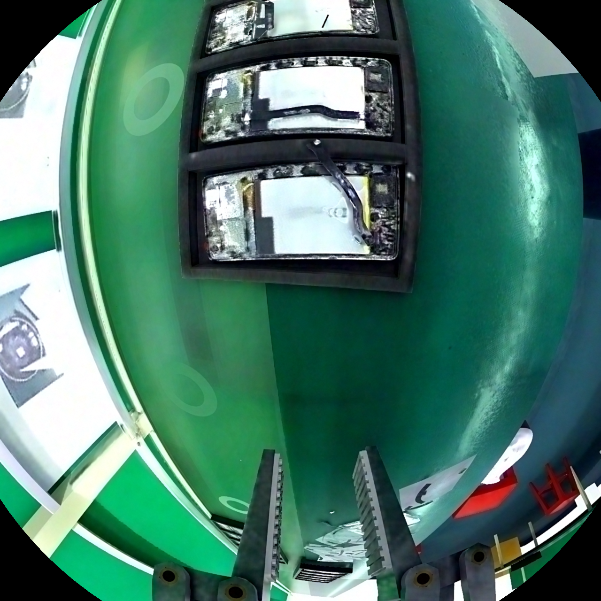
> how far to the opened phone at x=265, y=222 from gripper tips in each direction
Left 3.6 cm; up 9.6 cm; forward 13.3 cm.
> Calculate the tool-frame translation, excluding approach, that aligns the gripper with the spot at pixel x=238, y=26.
Left 6.7 cm; up 30.1 cm.
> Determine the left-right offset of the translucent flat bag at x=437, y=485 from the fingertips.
Right 21.6 cm.
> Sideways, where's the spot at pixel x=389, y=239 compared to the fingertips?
Right 5.8 cm.
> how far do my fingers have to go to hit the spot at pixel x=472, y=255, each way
Right 14.2 cm; up 7.9 cm; forward 11.9 cm.
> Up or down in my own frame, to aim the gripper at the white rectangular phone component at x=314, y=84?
Up.
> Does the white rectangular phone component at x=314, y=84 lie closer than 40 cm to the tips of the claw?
Yes.
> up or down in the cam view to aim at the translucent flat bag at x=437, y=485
Down.
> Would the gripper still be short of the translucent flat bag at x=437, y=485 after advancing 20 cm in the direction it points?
No.
